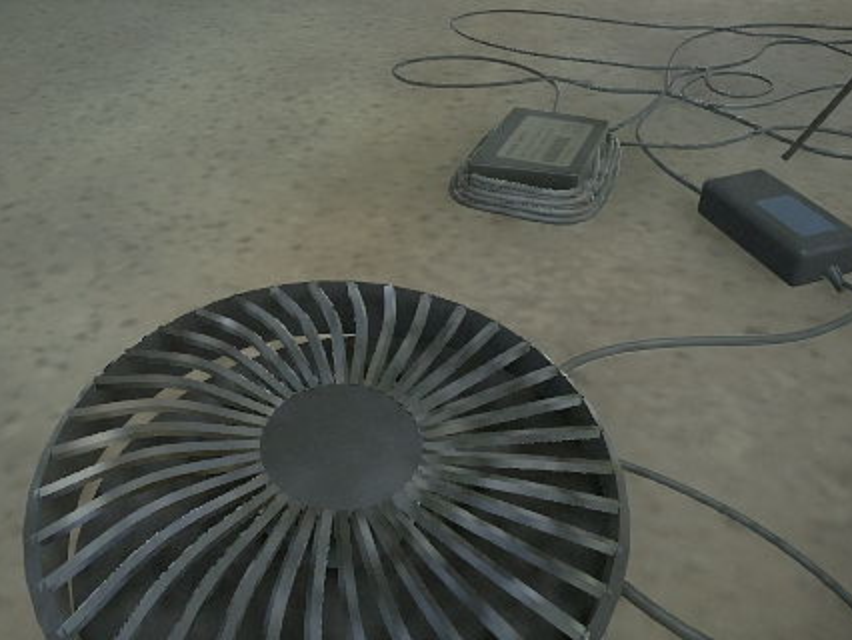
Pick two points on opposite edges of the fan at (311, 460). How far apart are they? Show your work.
Actual size ~ 20.5 cm
Endpoints: (38, 460), (617, 460)
Apparent size = 617 - 38 = 579 px
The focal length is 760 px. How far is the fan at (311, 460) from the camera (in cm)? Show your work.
Distance = focal length * actual size / apparent size = 760 * 20.5 / 579 = 26.9 cm
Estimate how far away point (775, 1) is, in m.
0.941
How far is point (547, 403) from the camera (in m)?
0.293
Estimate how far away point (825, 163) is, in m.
0.607
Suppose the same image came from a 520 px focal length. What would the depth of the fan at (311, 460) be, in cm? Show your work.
Distance = focal length * actual size / apparent size = 520 * 20.5 / 579 = 18.4 cm
